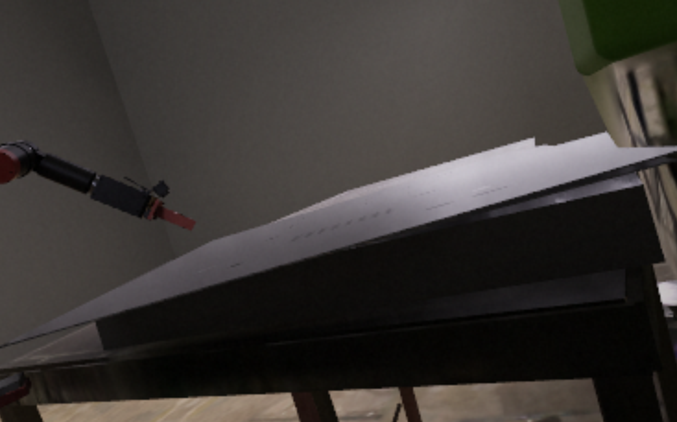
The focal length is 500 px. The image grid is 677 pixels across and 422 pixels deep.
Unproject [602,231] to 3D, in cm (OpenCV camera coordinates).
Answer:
(9.1, 0.7, 16.9)

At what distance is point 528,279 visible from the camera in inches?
7.20

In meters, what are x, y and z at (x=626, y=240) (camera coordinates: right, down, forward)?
(0.097, 0.010, 0.166)

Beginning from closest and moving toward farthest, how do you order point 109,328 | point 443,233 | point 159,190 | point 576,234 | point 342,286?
point 576,234 < point 443,233 < point 342,286 < point 109,328 < point 159,190

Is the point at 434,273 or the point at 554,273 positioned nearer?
the point at 554,273

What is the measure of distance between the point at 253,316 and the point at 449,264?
101 millimetres

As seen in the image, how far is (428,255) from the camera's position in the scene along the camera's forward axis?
0.651 feet

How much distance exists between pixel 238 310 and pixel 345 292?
0.060 meters

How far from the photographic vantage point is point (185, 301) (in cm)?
26.1

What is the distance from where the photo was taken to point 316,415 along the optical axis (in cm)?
74.6

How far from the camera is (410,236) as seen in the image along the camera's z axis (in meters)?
0.200

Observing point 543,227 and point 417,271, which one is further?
point 417,271

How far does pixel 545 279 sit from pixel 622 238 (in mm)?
29

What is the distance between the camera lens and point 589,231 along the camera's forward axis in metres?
0.171

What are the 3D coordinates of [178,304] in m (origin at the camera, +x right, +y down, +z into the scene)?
(-0.082, 0.049, 0.264)

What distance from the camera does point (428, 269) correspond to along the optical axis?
0.199m

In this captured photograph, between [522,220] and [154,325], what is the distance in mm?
199

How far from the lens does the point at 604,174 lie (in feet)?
0.623

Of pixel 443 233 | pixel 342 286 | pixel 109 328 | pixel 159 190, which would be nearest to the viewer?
pixel 443 233

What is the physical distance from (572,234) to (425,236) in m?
0.053

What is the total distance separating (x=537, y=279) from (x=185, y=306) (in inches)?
6.80

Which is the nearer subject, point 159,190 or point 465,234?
point 465,234

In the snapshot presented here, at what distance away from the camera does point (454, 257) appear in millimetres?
194
